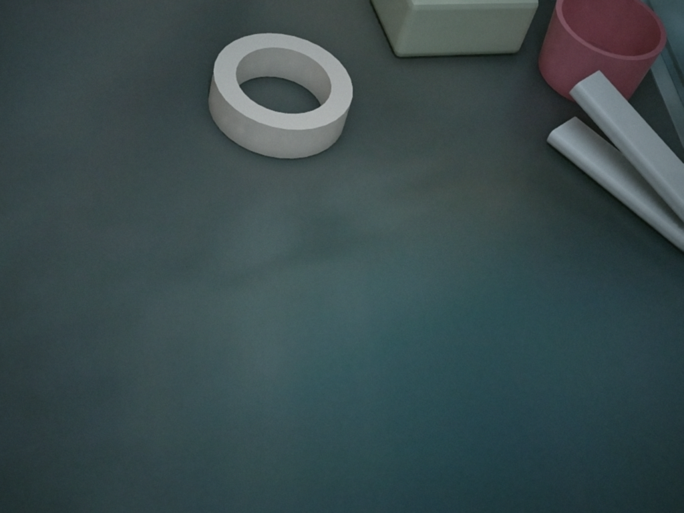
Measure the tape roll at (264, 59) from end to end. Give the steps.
True size ≈ 6.3 cm
Edges: (211, 83), (349, 108)
Size in the image = √((349 - 211)² + (108 - 83)²) = 140 px
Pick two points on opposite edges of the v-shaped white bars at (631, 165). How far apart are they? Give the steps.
True size ≈ 3.4 cm
Edges: (609, 192), (657, 134)
Size in the image = √((657 - 609)² + (192 - 134)²) = 75 px
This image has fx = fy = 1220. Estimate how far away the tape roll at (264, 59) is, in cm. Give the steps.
Depth = focal length × true size / size in the image = 1220 × 6.3 / 140 = 54.9 cm
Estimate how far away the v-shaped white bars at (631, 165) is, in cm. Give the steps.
Depth = focal length × true size / size in the image = 1220 × 3.4 / 75 = 55.3 cm
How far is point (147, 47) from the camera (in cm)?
57.4
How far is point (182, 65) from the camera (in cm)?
57.1
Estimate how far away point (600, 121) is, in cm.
56.1
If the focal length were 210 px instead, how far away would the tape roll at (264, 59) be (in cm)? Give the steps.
Depth = focal length × true size / size in the image = 210 × 6.3 / 140 = 9.4 cm
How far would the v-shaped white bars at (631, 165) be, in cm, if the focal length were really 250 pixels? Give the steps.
Depth = focal length × true size / size in the image = 250 × 3.4 / 75 = 11.3 cm
